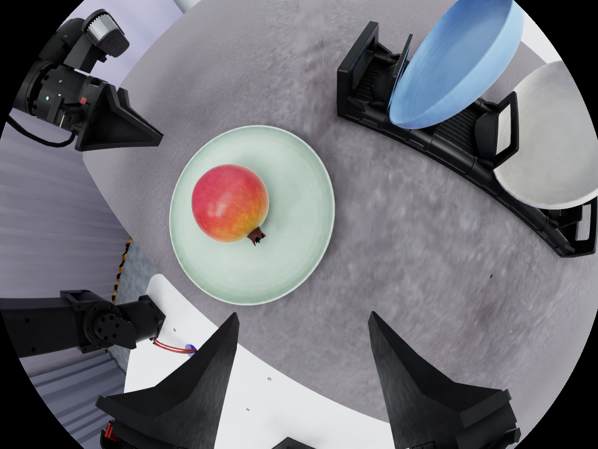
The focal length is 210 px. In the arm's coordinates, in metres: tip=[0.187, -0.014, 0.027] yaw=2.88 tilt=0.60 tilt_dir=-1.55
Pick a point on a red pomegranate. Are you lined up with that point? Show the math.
Red pomegranate: at (225, 200)
Where the gripper would land, going straight down: (321, 284)
Error right in the image: about -0.071 m
Error up in the image: about 0.078 m
Image right, in the arm's axes = (cos(yaw), sin(yaw)) = (cos(2.88), sin(2.88)) = (-0.966, 0.259)
Image up, in the arm's axes = (-sin(yaw), cos(yaw)) = (-0.259, -0.966)
Move = error right * image right + error up * image up = -0.071 * (-0.966, 0.259) + 0.078 * (-0.259, -0.966) = (0.048, -0.094) m
New position = tip + move = (0.187, -0.014) + (0.048, -0.094) = (0.235, -0.108) m
Distance to move = sqrt(0.048^2 + (-0.094)^2) = 0.106 m
Lined up (within 0.02 m)? 0.106 >= 0.02, so no
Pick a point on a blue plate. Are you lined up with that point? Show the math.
Blue plate: at (452, 51)
Where the gripper would land, going straight down: (321, 284)
Error right in the image: about 0.166 m
Error up in the image: about 0.250 m
Image right, in the arm's axes = (cos(yaw), sin(yaw)) = (cos(2.88), sin(2.88)) = (-0.966, 0.259)
Image up, in the arm's axes = (-sin(yaw), cos(yaw)) = (-0.259, -0.966)
Move = error right * image right + error up * image up = 0.166 * (-0.966, 0.259) + 0.250 * (-0.259, -0.966) = (-0.225, -0.199) m
New position = tip + move = (0.187, -0.014) + (-0.225, -0.199) = (-0.038, -0.213) m
Distance to move = sqrt((-0.225)^2 + (-0.199)^2) = 0.300 m
Lined up (within 0.02 m)? 0.300 >= 0.02, so no
